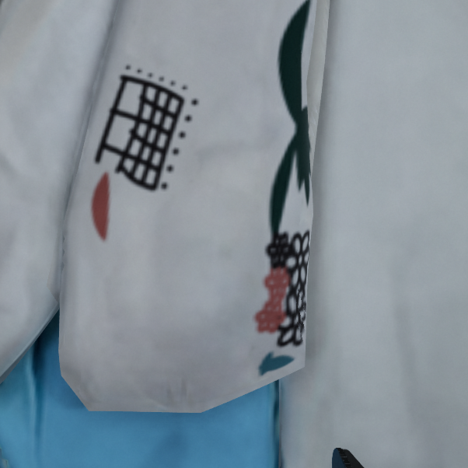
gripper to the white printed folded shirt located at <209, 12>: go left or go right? right
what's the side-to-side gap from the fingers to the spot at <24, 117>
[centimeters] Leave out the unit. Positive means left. +3.3
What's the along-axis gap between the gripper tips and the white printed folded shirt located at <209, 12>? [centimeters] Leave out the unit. 9.0
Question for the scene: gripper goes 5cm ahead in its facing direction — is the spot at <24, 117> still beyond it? Yes.
